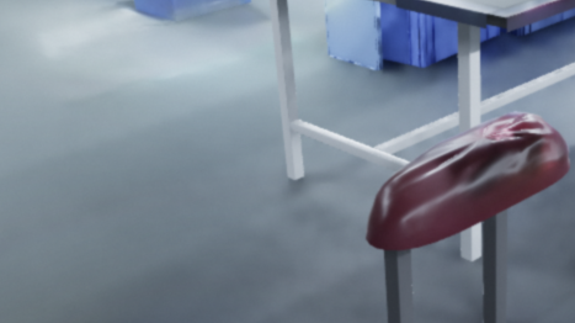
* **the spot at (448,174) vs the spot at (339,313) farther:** The spot at (339,313)
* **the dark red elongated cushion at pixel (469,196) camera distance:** 1.64 m
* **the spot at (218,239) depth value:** 2.58 m
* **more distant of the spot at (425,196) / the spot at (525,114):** The spot at (525,114)
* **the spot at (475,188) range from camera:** 1.65 m
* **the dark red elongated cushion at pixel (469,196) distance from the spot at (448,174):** 0.06 m
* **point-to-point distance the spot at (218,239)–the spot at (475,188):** 1.10 m
